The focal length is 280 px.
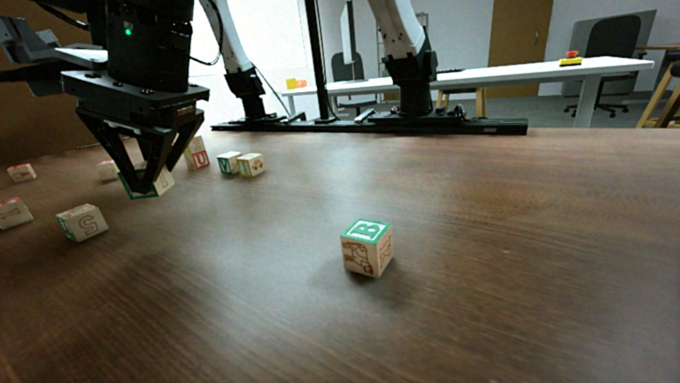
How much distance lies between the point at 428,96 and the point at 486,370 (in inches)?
20.65

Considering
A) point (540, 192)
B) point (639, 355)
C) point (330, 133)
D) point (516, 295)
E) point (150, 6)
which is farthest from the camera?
point (330, 133)

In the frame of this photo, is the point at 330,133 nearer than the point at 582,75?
Yes

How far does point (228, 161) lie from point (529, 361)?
1.463 ft

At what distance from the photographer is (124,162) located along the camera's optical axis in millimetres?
247

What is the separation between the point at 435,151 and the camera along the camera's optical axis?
1.523 feet

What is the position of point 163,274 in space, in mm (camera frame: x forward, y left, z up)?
(233, 149, -70)

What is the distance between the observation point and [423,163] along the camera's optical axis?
1.359 ft

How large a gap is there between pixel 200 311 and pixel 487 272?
0.658 ft

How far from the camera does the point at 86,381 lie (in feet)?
0.497

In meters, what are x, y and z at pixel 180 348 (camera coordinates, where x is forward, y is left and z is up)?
(0.164, 0.095, -0.093)

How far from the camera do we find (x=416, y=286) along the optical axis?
18.9 centimetres

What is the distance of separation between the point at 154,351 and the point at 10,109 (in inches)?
42.38

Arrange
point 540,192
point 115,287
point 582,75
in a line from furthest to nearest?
1. point 582,75
2. point 540,192
3. point 115,287

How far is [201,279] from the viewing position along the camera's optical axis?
0.725 feet

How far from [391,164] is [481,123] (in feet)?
0.763

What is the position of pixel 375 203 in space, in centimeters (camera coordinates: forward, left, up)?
(31.1, -4.0, -1.3)

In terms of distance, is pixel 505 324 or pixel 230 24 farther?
pixel 230 24

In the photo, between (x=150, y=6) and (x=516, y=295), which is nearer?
(x=516, y=295)

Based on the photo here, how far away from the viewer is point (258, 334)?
0.167 metres

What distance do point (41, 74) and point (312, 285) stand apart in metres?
0.269

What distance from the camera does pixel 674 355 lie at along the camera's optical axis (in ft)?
0.428

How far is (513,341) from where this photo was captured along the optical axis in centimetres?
14.6
